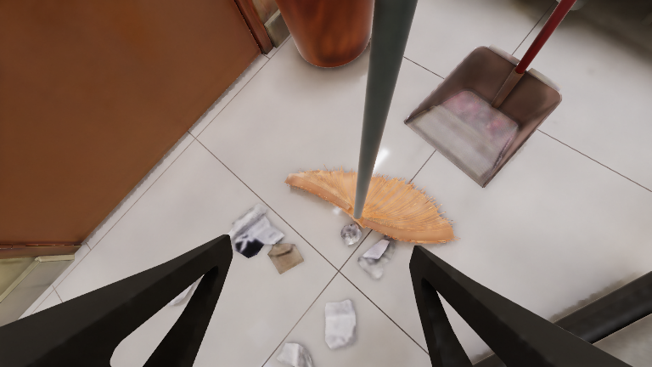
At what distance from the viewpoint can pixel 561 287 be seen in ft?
1.636

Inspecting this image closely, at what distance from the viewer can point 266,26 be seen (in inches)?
27.64

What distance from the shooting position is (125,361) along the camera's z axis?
600 mm

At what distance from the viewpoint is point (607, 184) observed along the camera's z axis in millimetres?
533

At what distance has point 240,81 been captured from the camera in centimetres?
76.5

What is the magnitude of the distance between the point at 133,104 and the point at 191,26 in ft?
0.782

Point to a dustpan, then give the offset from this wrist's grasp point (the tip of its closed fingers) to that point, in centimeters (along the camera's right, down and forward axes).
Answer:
[474, 138], offset (39.1, -15.1, 48.4)

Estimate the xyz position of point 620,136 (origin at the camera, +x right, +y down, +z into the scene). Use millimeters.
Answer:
(709, -114, 554)

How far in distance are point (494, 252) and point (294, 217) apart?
19.37 inches

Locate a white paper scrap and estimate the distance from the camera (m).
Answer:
[334, 333], 0.540 m

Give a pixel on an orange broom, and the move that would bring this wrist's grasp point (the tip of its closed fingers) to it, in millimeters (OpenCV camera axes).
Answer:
(379,194), offset (139, -4, 466)

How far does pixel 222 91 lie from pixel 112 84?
0.925ft

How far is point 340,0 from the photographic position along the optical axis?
0.506 meters

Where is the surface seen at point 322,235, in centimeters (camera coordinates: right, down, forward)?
(-1.0, 13.7, 60.2)

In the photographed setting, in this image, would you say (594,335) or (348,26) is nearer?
(594,335)

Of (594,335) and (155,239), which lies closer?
(594,335)

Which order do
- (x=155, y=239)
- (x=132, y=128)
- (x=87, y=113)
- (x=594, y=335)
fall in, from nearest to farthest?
(x=594, y=335)
(x=87, y=113)
(x=132, y=128)
(x=155, y=239)

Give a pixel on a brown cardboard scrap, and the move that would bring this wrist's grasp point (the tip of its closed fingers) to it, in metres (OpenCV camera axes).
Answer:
[283, 261], offset (-0.110, 0.170, 0.486)

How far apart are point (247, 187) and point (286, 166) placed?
130 mm

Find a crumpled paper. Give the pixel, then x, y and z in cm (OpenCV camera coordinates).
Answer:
(368, 259), at (10.4, 18.8, 56.9)

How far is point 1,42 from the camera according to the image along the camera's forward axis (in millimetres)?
371

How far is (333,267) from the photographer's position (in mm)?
579
